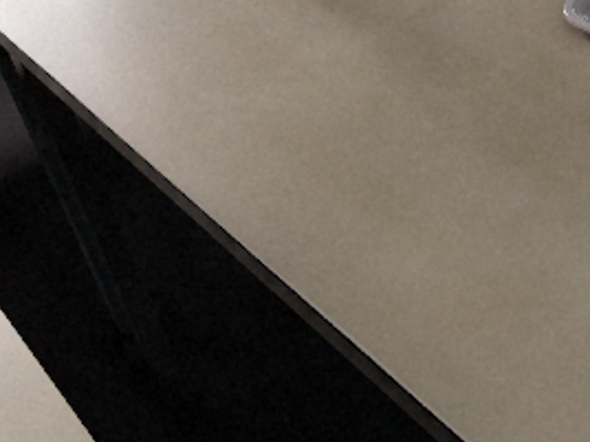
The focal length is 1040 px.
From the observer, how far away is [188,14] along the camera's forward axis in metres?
1.013

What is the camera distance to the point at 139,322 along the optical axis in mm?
1614

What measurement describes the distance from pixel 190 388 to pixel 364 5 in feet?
2.827

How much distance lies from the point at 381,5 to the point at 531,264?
14.28 inches

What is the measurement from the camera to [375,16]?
0.946 meters

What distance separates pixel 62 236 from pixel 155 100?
1.131 m

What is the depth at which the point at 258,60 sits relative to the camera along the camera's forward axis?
36.57 inches

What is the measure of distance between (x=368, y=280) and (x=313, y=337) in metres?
0.988

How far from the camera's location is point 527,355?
0.632 meters

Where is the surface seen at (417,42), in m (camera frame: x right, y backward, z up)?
(0.106, -0.902, 0.155)

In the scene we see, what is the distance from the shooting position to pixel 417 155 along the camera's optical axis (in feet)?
2.594

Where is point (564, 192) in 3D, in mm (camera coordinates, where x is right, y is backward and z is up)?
(189, -730, 20)

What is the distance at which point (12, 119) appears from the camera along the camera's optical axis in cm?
232.4

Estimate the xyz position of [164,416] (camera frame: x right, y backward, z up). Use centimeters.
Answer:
(-20.4, -161.8, -30.6)

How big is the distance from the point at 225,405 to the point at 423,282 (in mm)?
970

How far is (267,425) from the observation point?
1568 mm

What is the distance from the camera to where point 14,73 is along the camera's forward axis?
4.599 feet
